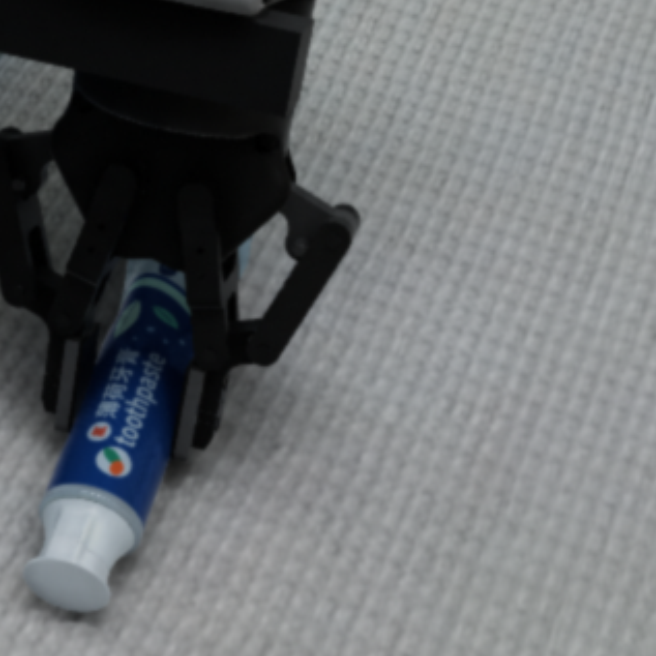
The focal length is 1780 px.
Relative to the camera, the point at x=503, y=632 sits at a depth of 622 mm.
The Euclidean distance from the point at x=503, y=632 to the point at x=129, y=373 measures 161 mm.
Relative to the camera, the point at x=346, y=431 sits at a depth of 671 mm.
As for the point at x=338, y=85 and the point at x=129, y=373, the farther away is the point at x=338, y=85.
